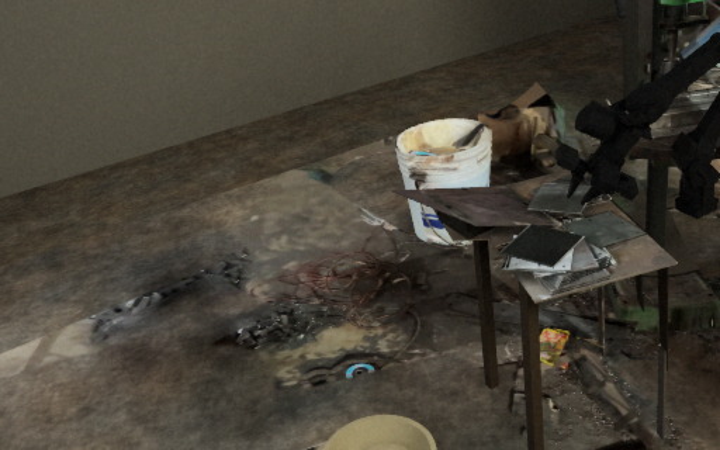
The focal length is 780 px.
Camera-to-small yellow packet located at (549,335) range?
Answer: 223 centimetres
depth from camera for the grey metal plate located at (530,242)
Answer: 162 centimetres
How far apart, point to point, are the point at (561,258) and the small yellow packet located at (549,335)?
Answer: 74 centimetres
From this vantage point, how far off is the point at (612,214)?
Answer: 173 centimetres
